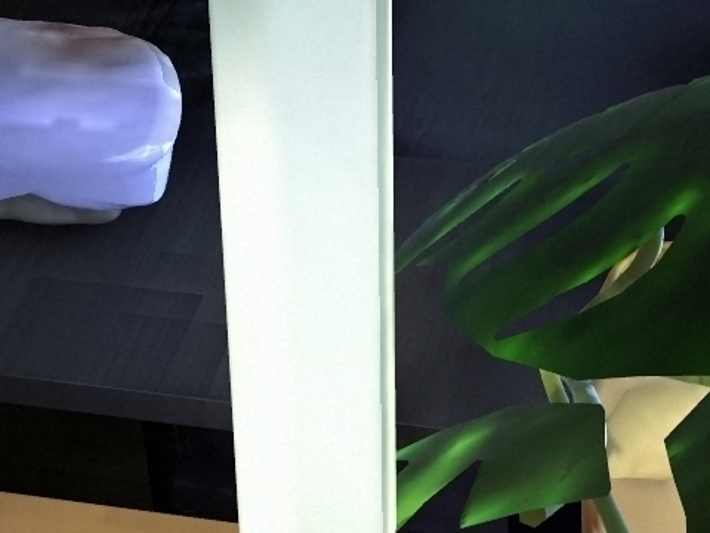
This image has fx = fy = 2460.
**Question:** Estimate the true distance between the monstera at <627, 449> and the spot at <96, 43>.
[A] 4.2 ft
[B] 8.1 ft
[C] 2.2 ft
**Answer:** C

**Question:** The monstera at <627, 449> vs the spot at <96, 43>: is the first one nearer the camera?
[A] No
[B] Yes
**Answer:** B

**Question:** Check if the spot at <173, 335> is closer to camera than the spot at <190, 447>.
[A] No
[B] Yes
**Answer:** B

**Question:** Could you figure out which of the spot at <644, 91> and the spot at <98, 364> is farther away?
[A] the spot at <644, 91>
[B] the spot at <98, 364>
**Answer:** A

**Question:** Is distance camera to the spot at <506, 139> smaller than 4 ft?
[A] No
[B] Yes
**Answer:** A

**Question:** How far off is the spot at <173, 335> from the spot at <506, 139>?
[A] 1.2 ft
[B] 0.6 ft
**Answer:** A

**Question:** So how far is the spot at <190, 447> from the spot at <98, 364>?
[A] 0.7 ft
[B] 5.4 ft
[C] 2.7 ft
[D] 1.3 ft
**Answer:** D

